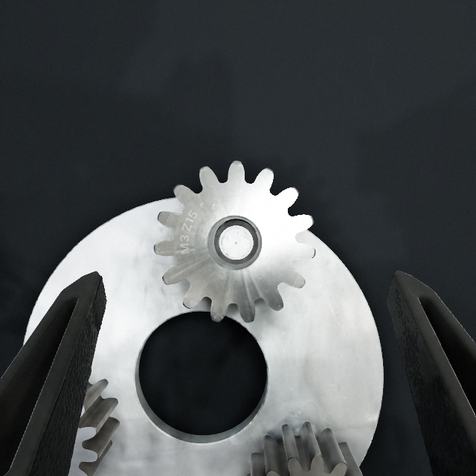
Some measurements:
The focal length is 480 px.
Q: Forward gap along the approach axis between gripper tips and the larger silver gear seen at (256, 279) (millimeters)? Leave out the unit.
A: 18
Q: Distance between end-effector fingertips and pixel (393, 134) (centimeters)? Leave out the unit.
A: 9.9
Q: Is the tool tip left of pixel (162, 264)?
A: Nope
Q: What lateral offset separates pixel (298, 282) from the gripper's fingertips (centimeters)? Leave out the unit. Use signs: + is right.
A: 1.6
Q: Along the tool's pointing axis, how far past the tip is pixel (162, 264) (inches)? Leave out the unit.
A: 1.7
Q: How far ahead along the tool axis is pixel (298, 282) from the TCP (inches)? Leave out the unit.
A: 0.7
